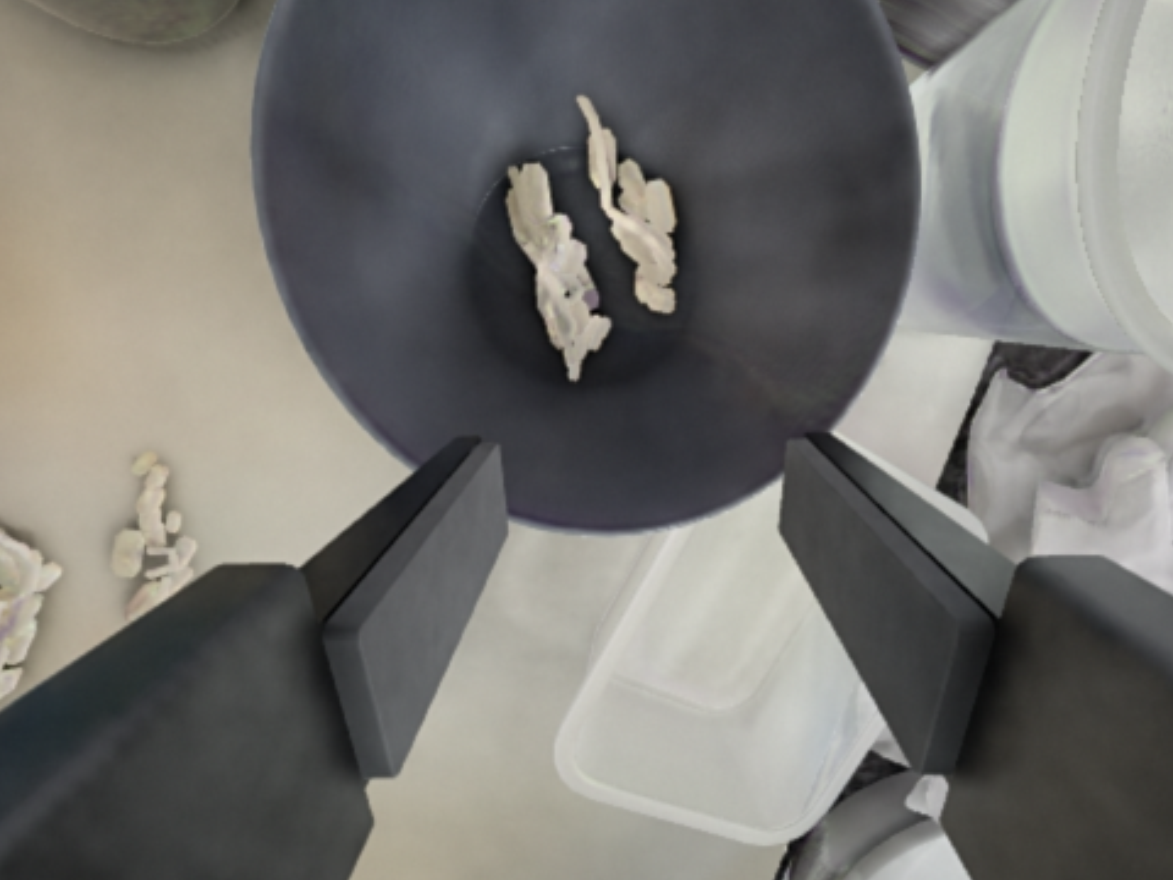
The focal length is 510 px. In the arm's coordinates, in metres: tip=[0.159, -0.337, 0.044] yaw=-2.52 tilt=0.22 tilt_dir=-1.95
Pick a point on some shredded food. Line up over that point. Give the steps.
Shredded food: at (543, 223)
Spot straight below the gripper: (582, 406)
Error right in the image: about -0.011 m
Error up in the image: about 0.062 m
Image right, in the arm's axes = (cos(yaw), sin(yaw)) = (cos(-2.52), sin(-2.52)) = (-0.813, -0.582)
Image up, in the arm's axes = (-sin(yaw), cos(yaw)) = (0.582, -0.813)
Move = error right * image right + error up * image up = -0.011 * (-0.813, -0.582) + 0.062 * (0.582, -0.813) = (0.045, -0.044) m
Goal = tip + move = (0.159, -0.337) + (0.045, -0.044) = (0.204, -0.381) m
Length of the move = sqrt(0.045^2 + (-0.044)^2) = 0.063 m
Already lined up (within 0.02 m)? 0.063 >= 0.02, so no
